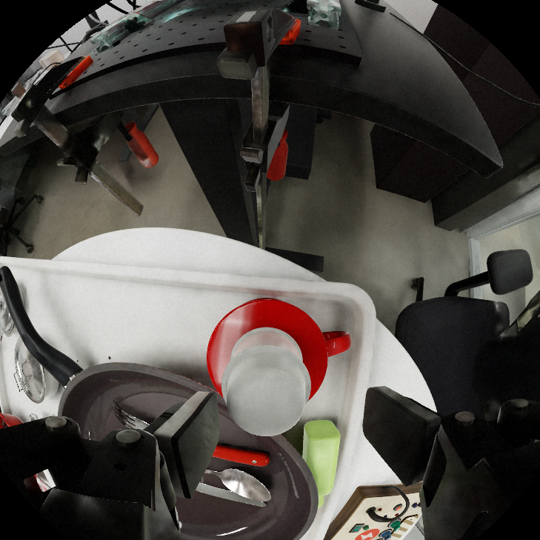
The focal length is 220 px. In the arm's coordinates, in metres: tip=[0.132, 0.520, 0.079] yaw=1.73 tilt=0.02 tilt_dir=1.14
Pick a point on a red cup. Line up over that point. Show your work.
Red cup: pixel (310, 338)
Spot straight below the gripper: (281, 373)
Gap right in the image: about 0.019 m
Gap up in the image: about 0.022 m
Image right, in the arm's axes = (cos(yaw), sin(yaw)) = (cos(1.73), sin(1.73)) = (-0.159, 0.987)
Image up, in the arm's axes = (-sin(yaw), cos(yaw)) = (-0.987, -0.159)
Move = gap right * image right + gap up * image up = 0.019 * (-0.159, 0.987) + 0.022 * (-0.987, -0.159) = (-0.025, 0.015) m
New position = tip + move = (0.132, 0.520) + (-0.025, 0.015) = (0.107, 0.535) m
Length of the move = sqrt((-0.025)^2 + 0.015^2) = 0.029 m
Lined up before the move (within 0.02 m)? 0.029 >= 0.02, so no
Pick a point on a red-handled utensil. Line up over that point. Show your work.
Red-handled utensil: pixel (250, 487)
Spot straight below the gripper: (281, 373)
Gap right in the image: about -0.030 m
Gap up in the image: about -0.165 m
Image right, in the arm's axes = (cos(yaw), sin(yaw)) = (cos(1.73), sin(1.73)) = (-0.159, 0.987)
Image up, in the arm's axes = (-sin(yaw), cos(yaw)) = (-0.987, -0.159)
Move = gap right * image right + gap up * image up = -0.030 * (-0.159, 0.987) + (-0.165) * (-0.987, -0.159) = (0.168, -0.003) m
New position = tip + move = (0.132, 0.520) + (0.168, -0.003) = (0.300, 0.517) m
Length of the move = sqrt(0.168^2 + (-0.003)^2) = 0.168 m
Lined up before the move (within 0.02 m)? 0.168 >= 0.02, so no
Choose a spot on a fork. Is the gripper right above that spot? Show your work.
Fork: pixel (249, 455)
Spot straight below the gripper: (281, 373)
Gap right in the image: about -0.030 m
Gap up in the image: about -0.115 m
Image right, in the arm's axes = (cos(yaw), sin(yaw)) = (cos(1.73), sin(1.73)) = (-0.159, 0.987)
Image up, in the arm's axes = (-sin(yaw), cos(yaw)) = (-0.987, -0.159)
Move = gap right * image right + gap up * image up = -0.030 * (-0.159, 0.987) + (-0.115) * (-0.987, -0.159) = (0.118, -0.011) m
New position = tip + move = (0.132, 0.520) + (0.118, -0.011) = (0.250, 0.509) m
Length of the move = sqrt(0.118^2 + (-0.011)^2) = 0.119 m
Lined up (within 0.02 m)? 0.119 >= 0.02, so no
